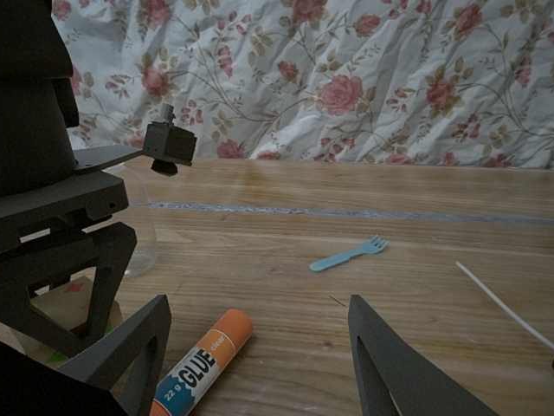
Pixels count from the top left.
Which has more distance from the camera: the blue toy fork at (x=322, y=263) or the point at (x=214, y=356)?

The blue toy fork at (x=322, y=263).

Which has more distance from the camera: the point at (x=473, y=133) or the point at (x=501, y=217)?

The point at (x=473, y=133).

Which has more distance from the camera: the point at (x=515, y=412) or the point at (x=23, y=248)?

The point at (x=515, y=412).

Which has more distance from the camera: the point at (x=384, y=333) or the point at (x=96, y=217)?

The point at (x=96, y=217).

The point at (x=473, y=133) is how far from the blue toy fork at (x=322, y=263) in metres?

0.521m.

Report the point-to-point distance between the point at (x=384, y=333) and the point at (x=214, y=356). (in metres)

0.164m.

